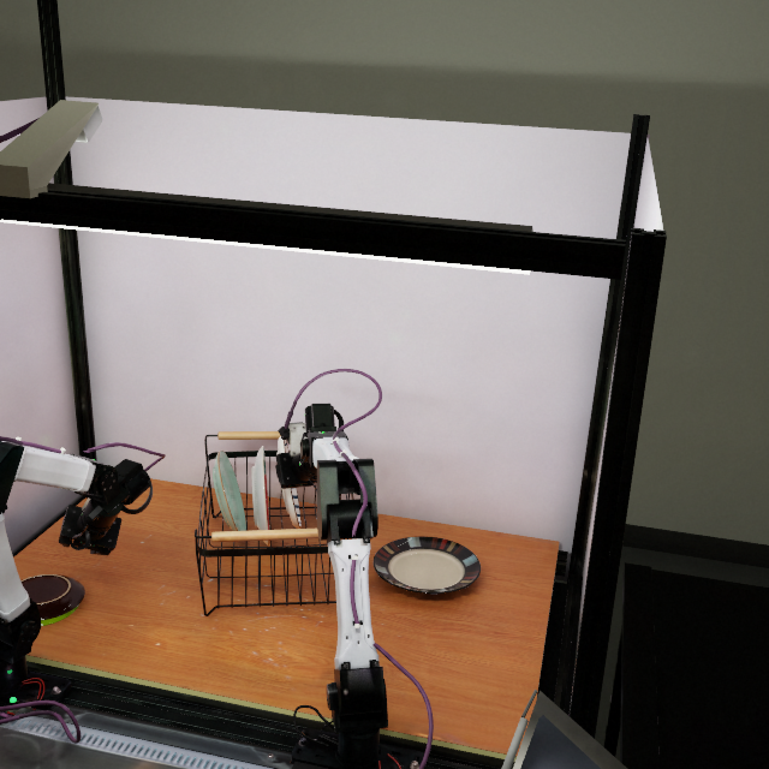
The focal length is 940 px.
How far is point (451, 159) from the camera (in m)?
1.897
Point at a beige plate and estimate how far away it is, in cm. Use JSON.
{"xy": [407, 560], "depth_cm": 201.0}
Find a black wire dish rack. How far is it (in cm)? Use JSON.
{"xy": [258, 534], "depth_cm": 171.3}
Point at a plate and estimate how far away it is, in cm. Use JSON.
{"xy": [261, 499], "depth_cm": 193.7}
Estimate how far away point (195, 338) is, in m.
2.175
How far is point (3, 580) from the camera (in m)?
1.496
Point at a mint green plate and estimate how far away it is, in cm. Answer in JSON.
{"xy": [227, 492], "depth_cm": 205.9}
